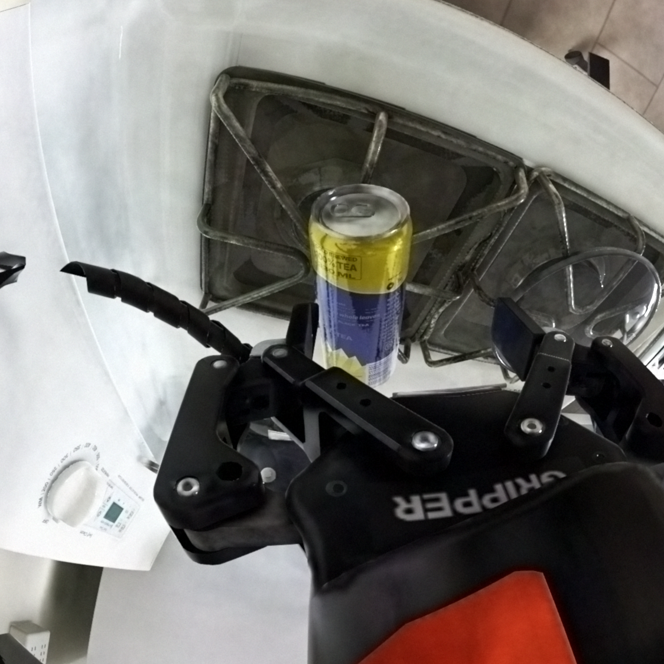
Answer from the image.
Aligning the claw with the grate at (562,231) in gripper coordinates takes 0.126 m right and 0.025 m up.
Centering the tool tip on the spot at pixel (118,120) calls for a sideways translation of 0.174 m left.
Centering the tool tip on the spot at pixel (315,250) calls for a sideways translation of 0.040 m left.
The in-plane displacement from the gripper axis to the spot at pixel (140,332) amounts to 0.235 m left and 0.105 m down.
